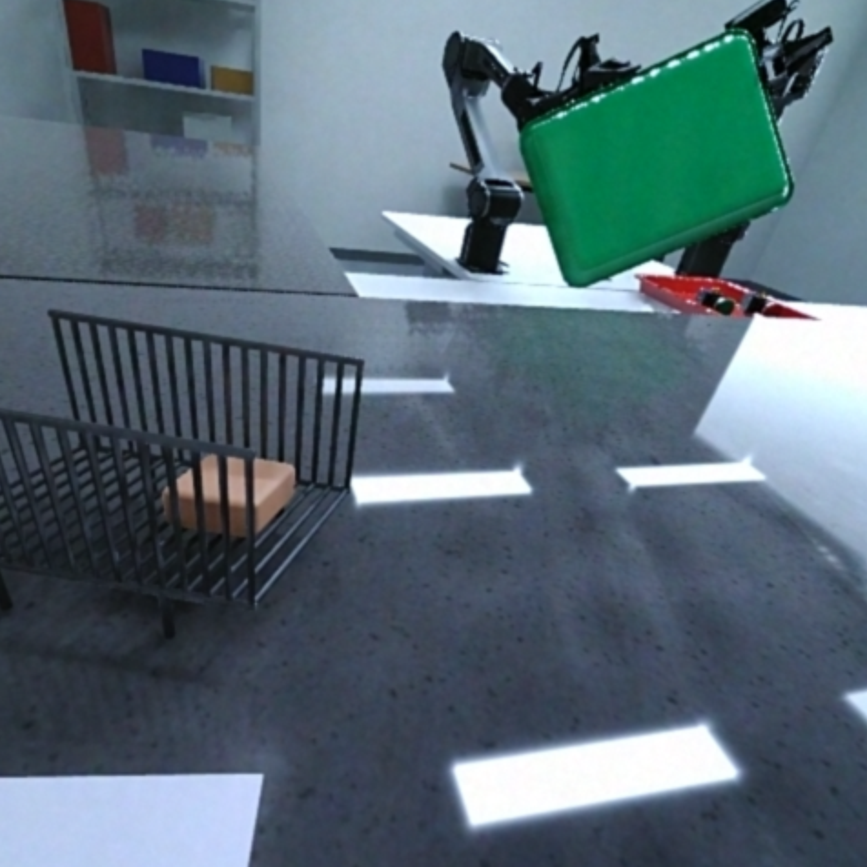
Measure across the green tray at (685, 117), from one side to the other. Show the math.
Real size: about 24.5 cm
Edges: (625, 78), (692, 243)
Size in the image = sqrt((692 - 625)^2 + (243 - 78)^2) = 178 px
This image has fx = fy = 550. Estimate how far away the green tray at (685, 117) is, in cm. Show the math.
Distance = focal length * real size / size in the image = 550 * 24.5 / 178 = 75.7 cm
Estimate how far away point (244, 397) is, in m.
0.221
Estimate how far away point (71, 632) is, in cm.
19.2
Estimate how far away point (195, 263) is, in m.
0.578
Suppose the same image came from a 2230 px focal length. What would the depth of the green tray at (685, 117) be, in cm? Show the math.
Distance = focal length * real size / size in the image = 2230 * 24.5 / 178 = 306.9 cm
